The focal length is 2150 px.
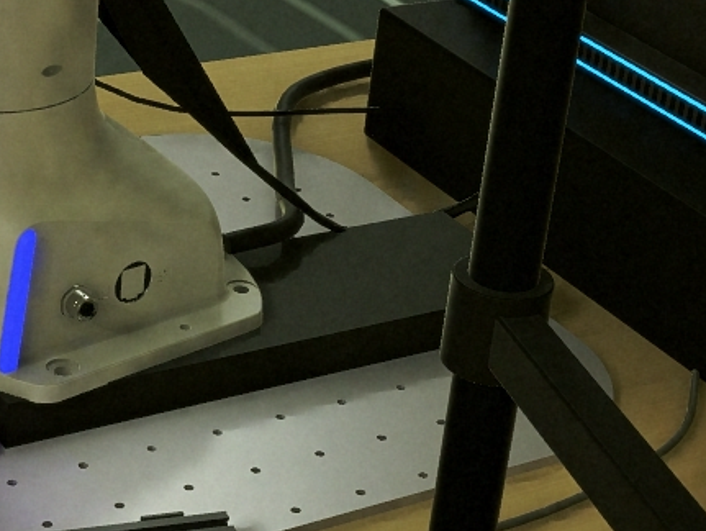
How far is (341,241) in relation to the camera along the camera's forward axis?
1.255 meters

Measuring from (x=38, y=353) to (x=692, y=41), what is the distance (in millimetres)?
468

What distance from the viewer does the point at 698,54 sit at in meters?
1.308

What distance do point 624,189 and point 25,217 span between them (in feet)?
1.242

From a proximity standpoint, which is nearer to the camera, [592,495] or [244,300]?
[592,495]

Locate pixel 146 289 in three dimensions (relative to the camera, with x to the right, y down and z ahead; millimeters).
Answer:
(-107, 12, 1112)

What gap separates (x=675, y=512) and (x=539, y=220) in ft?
0.498

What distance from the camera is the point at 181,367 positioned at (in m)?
1.106

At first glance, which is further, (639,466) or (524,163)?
(524,163)

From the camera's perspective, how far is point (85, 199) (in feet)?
3.489

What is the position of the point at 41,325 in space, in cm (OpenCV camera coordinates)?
(-15.5, 3.0, 107.0)

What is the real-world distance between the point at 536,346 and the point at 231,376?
1.074ft

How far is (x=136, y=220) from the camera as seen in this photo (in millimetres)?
1086

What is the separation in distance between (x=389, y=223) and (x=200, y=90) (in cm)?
16.2

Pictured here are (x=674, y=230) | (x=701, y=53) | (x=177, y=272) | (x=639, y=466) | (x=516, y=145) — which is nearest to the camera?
(x=639, y=466)

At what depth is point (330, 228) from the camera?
1.261 meters

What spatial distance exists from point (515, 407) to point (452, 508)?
53mm

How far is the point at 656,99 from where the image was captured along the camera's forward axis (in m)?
1.315

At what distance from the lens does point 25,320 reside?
106.1 cm

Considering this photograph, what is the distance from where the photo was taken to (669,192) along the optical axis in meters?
1.219

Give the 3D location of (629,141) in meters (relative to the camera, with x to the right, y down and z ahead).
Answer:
(0.164, -0.074, 1.276)

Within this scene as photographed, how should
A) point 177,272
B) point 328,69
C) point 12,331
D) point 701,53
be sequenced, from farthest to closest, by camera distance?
point 328,69 > point 701,53 > point 177,272 > point 12,331
